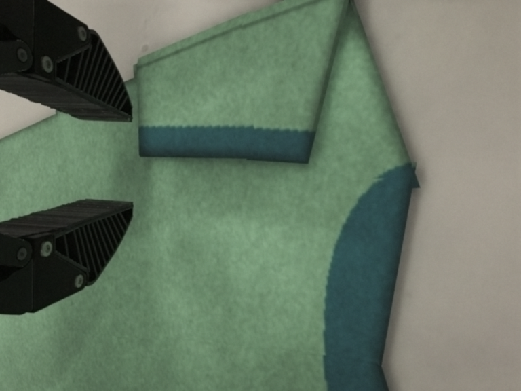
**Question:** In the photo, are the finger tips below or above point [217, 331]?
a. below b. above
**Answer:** b

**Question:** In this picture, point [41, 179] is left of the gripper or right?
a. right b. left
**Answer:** b

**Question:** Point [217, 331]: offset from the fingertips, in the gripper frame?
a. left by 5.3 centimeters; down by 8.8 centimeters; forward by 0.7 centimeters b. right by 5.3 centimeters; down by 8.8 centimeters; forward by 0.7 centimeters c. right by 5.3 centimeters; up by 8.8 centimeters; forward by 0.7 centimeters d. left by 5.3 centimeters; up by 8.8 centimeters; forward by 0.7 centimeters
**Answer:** b

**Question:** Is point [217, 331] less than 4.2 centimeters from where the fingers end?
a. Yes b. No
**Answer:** b

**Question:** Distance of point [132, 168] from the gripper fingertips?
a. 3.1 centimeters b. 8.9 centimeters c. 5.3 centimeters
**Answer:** a

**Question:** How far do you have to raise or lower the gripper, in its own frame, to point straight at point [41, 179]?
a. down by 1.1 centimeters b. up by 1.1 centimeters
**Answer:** a

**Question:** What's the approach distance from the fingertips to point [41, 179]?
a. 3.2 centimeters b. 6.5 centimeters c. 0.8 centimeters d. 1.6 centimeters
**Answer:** b

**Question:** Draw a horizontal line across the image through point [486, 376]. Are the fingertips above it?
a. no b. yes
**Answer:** b

